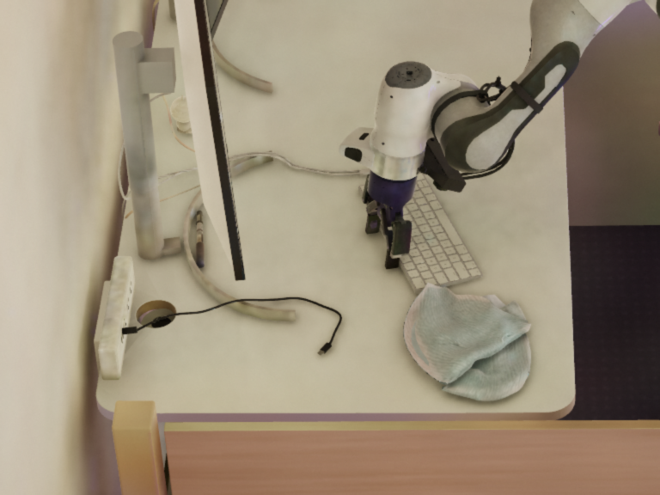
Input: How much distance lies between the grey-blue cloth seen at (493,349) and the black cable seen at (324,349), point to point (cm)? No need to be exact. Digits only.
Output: 26
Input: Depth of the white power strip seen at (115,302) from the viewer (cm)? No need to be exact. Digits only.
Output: 399
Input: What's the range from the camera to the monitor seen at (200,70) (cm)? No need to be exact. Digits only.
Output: 366
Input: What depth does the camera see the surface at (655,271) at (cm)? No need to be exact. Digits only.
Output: 548
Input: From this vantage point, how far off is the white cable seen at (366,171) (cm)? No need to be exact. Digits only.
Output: 431
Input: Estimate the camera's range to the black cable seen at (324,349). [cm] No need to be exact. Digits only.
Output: 398
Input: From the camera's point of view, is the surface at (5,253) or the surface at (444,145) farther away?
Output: surface at (444,145)
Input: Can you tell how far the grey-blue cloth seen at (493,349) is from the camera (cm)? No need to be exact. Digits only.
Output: 394
